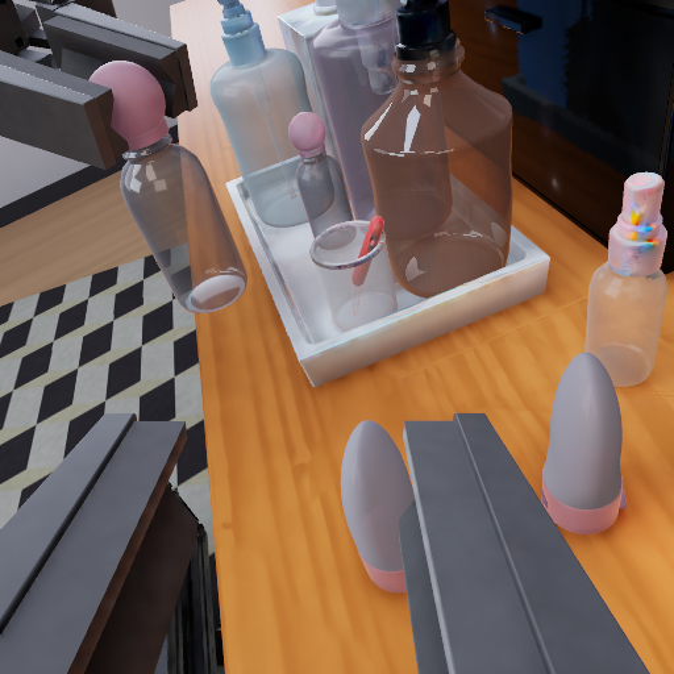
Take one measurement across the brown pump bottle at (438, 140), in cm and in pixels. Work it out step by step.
Physical span ~ 12.1 cm
Endpoints: (422, 59), (468, 281)
Span in the image = sqrt((468 - 422)**2 + (281 - 59)**2) = 227 px
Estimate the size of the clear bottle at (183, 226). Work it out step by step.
Physical span ~ 6.8 cm
Endpoints: (147, 146), (220, 309)
Span in the image = sqrt((220 - 147)**2 + (309 - 146)**2) = 179 px
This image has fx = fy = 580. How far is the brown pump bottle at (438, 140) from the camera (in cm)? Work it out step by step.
Distance = focal length * physical span / span in the image = 580 * 12.1 / 227 = 30.9 cm
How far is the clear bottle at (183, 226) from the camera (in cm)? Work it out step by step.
Distance = focal length * physical span / span in the image = 580 * 6.8 / 179 = 22.0 cm
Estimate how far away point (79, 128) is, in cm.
18.0
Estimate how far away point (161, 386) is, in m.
1.534
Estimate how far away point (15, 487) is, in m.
1.393
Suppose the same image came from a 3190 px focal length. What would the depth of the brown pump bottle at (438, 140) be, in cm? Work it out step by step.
Distance = focal length * physical span / span in the image = 3190 * 12.1 / 227 = 170.0 cm
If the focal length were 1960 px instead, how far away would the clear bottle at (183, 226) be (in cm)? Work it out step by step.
Distance = focal length * physical span / span in the image = 1960 * 6.8 / 179 = 74.5 cm
